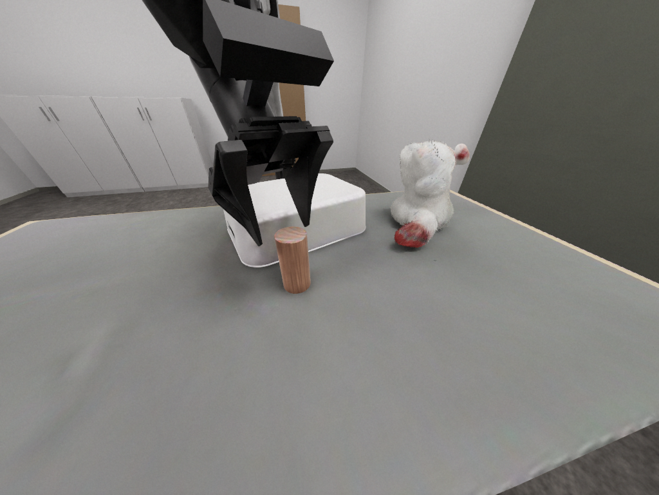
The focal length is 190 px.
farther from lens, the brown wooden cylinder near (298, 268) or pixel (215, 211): Pixel (215, 211).
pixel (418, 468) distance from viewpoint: 15.6 cm.
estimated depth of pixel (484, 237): 43.7 cm.
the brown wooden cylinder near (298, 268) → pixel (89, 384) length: 24.7 cm.
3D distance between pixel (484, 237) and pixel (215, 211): 68.1 cm.
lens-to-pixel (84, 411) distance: 18.4 cm.
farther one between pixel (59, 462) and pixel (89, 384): Pixel (89, 384).
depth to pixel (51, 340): 24.0 cm.
